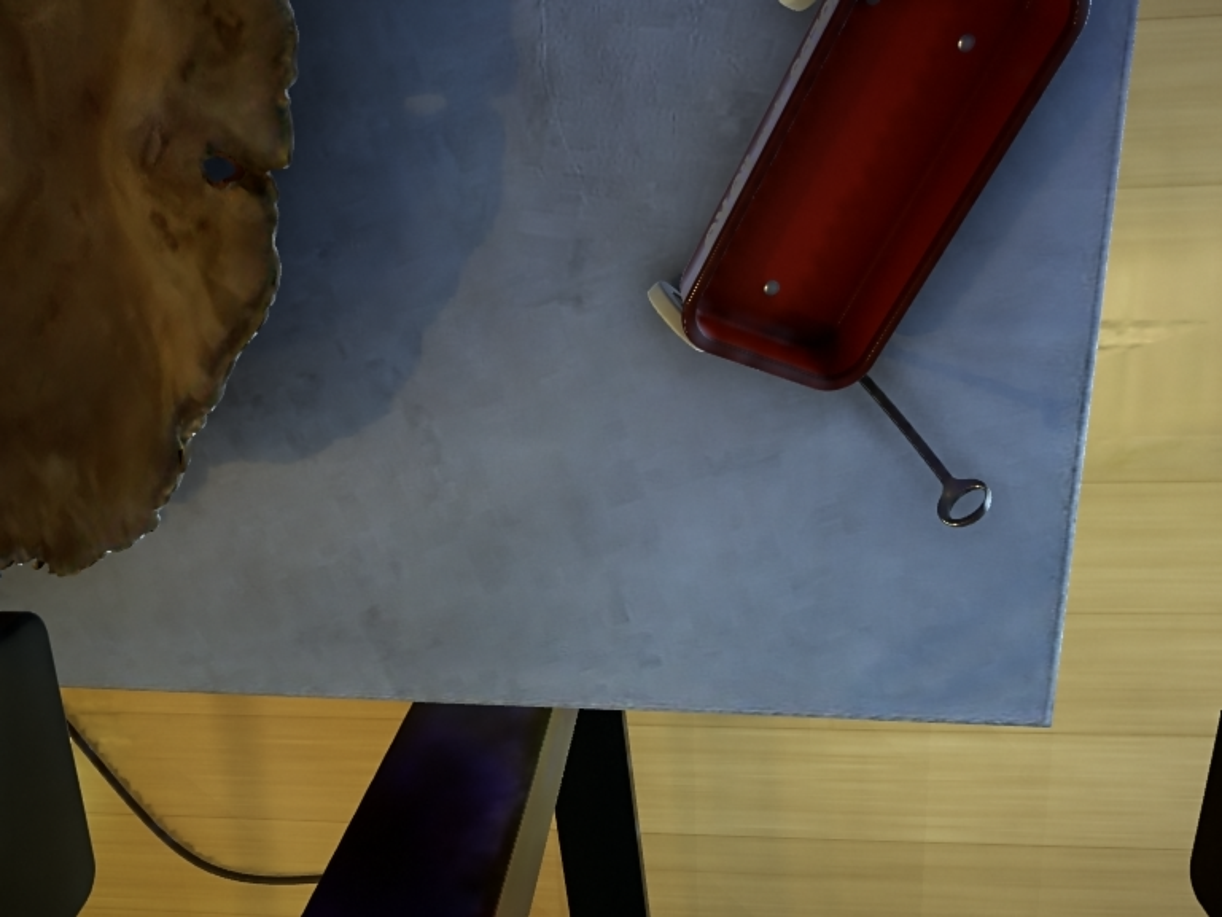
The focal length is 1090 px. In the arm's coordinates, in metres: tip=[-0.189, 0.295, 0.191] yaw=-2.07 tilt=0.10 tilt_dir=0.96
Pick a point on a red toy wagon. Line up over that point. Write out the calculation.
Red toy wagon: pixel (826, 285)
Going straight down, the gripper lands at: (699, 299)
Offset right in the image ≈ 0.029 m
Offset up in the image ≈ -0.001 m
Image right, in the arm's axes = (cos(yaw), sin(yaw)) = (cos(-2.07), sin(-2.07)) = (-0.479, -0.878)
Image up, in the arm's axes = (-sin(yaw), cos(yaw)) = (0.878, -0.479)
Move = offset right × image right + offset up × image up = 0.029 × (-0.479, -0.878) + (-0.001) × (0.878, -0.479) = (-0.015, -0.025) m
New position = tip + move = (-0.189, 0.295) + (-0.015, -0.025) = (-0.204, 0.270) m
Distance to move = √((-0.015)² + (-0.025)²) = 0.029 m
Lined up before moving (within 0.02 m)? 0.029 ≥ 0.02, so no
